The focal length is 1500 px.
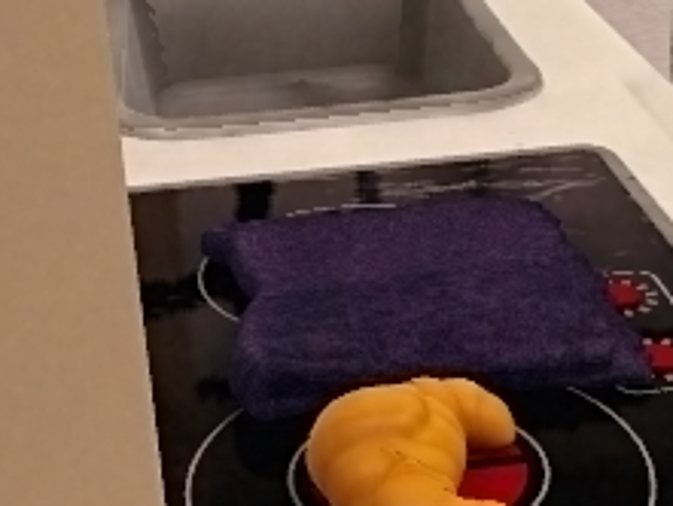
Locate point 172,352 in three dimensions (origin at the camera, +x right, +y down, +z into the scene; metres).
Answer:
(-0.044, 0.027, 0.401)

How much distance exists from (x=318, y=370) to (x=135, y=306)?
0.15 meters

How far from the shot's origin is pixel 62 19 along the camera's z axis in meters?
0.19

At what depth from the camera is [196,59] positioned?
788 millimetres

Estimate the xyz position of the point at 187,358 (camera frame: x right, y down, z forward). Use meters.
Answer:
(-0.040, 0.028, 0.398)

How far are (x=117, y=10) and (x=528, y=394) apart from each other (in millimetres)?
397

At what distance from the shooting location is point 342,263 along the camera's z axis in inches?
16.34

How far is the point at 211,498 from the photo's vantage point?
1.108ft

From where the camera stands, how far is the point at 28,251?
20.3 centimetres

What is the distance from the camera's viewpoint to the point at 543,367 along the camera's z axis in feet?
1.20

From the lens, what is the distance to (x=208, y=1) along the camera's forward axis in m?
0.77

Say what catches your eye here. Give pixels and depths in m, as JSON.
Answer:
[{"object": "yellow croissant", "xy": [409, 486], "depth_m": 0.309}, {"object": "purple cloth", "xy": [537, 294], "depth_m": 0.386}]

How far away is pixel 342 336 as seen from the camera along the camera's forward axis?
36.7 cm
